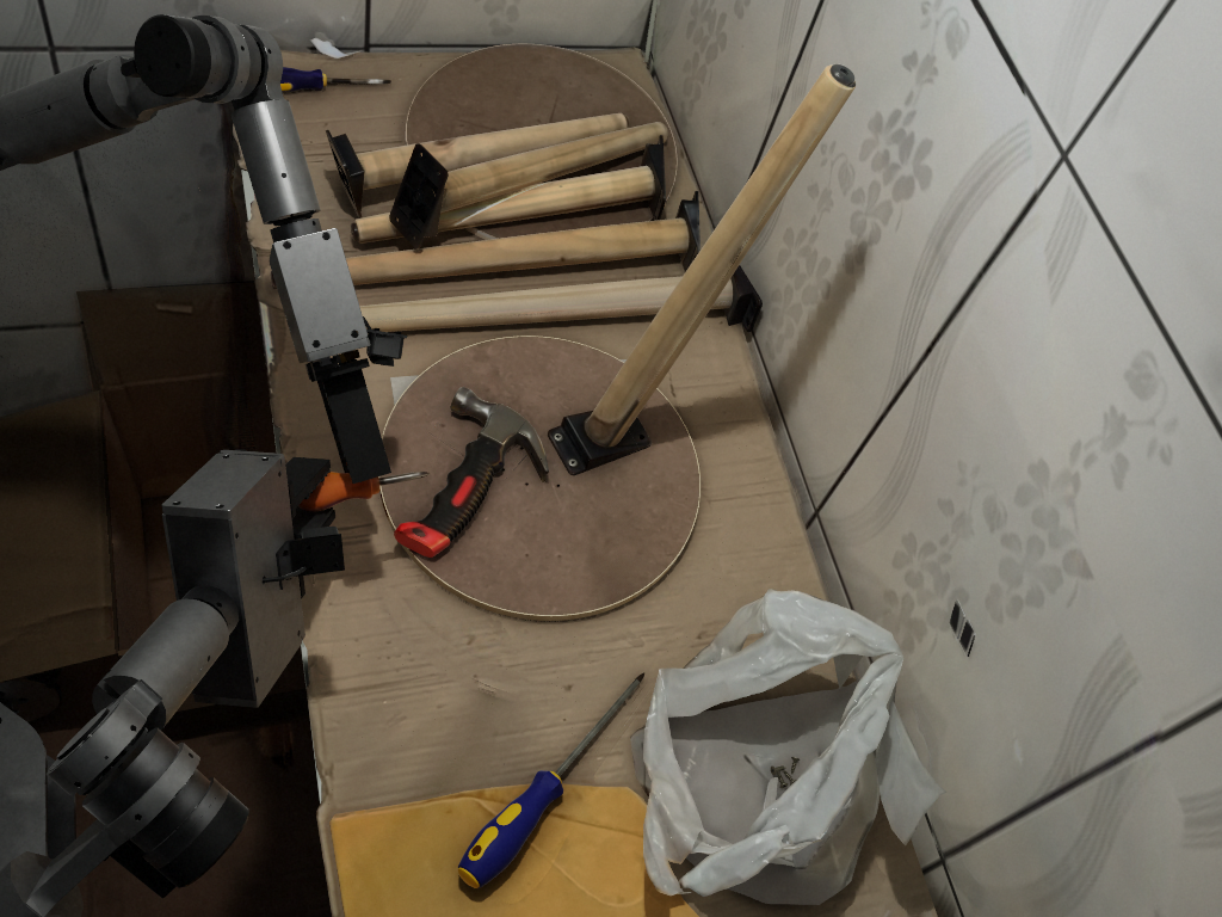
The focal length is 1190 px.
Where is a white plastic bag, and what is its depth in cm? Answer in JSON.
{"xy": [763, 861], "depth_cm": 78.3}
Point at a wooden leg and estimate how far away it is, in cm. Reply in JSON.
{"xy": [426, 189], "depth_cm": 110.4}
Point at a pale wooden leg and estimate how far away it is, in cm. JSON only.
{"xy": [545, 309], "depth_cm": 112.4}
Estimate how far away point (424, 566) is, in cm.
98.4
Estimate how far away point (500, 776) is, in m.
0.917
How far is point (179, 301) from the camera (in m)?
1.573
